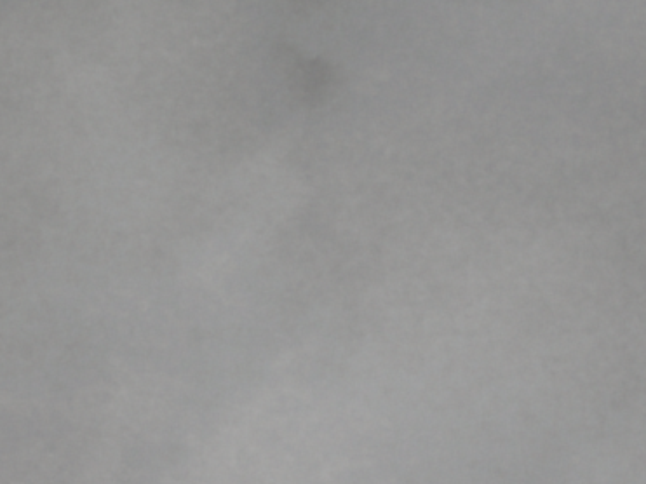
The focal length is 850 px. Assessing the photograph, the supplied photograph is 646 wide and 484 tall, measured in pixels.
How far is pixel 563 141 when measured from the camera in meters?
0.388

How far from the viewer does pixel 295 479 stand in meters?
0.364

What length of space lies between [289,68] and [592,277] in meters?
0.166

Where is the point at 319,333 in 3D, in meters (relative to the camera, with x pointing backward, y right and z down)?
(-0.373, -0.002, 0.040)

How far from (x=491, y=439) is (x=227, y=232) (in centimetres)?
14.8

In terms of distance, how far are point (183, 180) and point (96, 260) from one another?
53 millimetres

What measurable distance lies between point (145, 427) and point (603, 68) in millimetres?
262

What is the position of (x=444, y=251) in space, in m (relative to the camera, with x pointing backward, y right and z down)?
(-0.380, 0.055, 0.004)

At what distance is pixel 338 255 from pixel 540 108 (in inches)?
4.50

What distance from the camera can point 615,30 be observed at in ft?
1.299

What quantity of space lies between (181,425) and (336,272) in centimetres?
9.5

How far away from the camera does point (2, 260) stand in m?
0.376

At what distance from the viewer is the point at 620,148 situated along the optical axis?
0.388 m

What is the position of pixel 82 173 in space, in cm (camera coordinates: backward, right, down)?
(-38.2, -10.8, -3.1)

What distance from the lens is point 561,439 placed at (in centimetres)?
36.8

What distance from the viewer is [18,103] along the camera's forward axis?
38.6 cm

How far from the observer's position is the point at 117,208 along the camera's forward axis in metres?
0.380

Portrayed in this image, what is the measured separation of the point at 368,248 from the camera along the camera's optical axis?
379 millimetres
